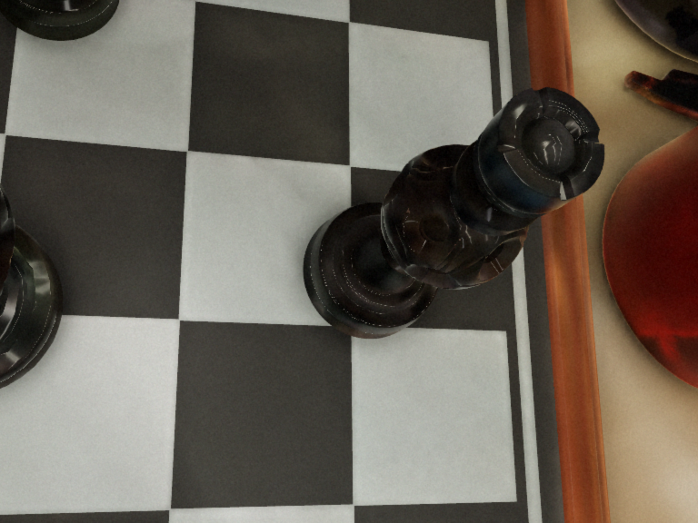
Operator: From where the camera sits, does the dark rook seen at x=414, y=230 lie nearer than pixel x=145, y=260?
Robot: Yes.
Operator: Pixel x=331, y=74 to the dark rook seen at x=414, y=230, how far?
Robot: About 7.4 centimeters.
Operator: How far is pixel x=645, y=296 located from pixel x=57, y=413?
Robot: About 15.2 centimeters.
Operator: Which of these is closer to the viewer: pixel x=57, y=413 or pixel x=518, y=281?
Robot: Pixel x=57, y=413.
Operator: What's the range from the camera to pixel x=331, y=74?
Robot: About 18.0 centimeters.
Operator: Is pixel x=645, y=296 set back farther from the camera than pixel x=153, y=299?
Robot: Yes.
Operator: In this picture, how far from the camera is pixel x=284, y=28?
Robot: About 17.9 centimeters.
